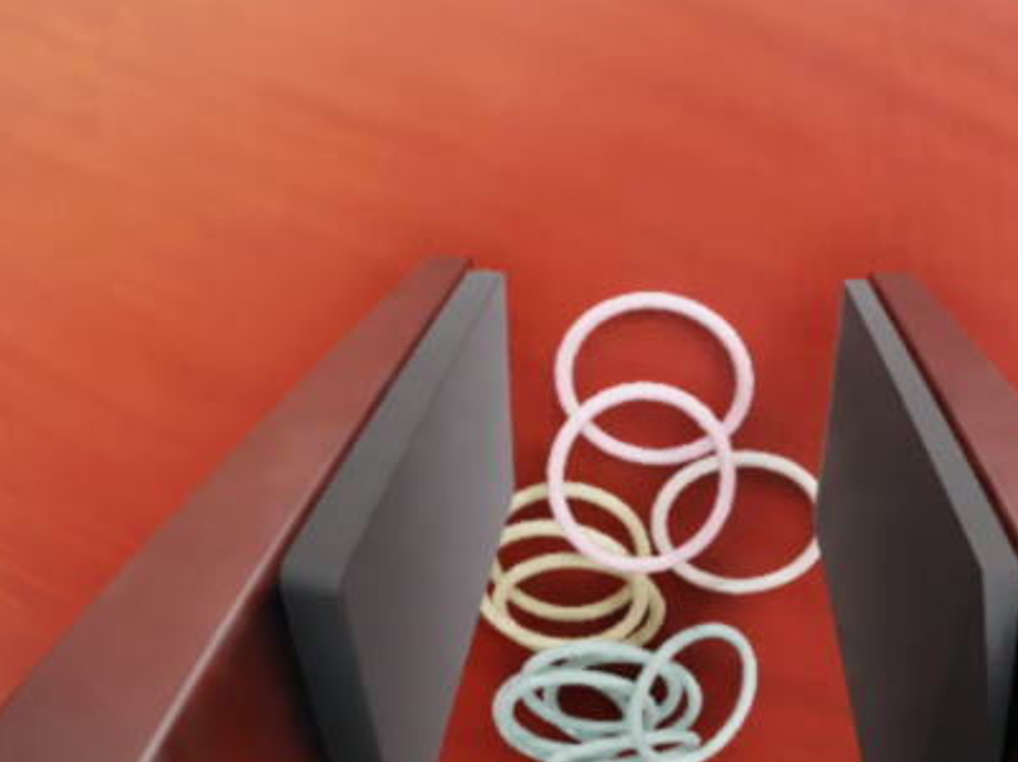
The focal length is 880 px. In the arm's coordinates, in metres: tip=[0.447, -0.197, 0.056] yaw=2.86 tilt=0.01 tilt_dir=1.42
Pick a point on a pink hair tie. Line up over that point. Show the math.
Pink hair tie: pixel (620, 392)
Where the gripper would land: (667, 327)
Gap right in the picture: about -0.005 m
Gap up in the picture: about -0.006 m
Picture right, in the arm's axes = (cos(yaw), sin(yaw)) = (cos(2.86), sin(2.86)) = (-0.961, 0.278)
Picture up, in the arm's axes = (-sin(yaw), cos(yaw)) = (-0.278, -0.961)
Move = gap right * picture right + gap up * picture up = -0.005 * (-0.961, 0.278) + (-0.006) * (-0.278, -0.961) = (0.006, 0.004) m
Target = tip + move = (0.447, -0.197) + (0.006, 0.004) = (0.453, -0.193) m
Distance to move = sqrt(0.006^2 + 0.004^2) = 0.007 m
Lined up to begin with (within 0.02 m)? 0.007 < 0.02, so yes
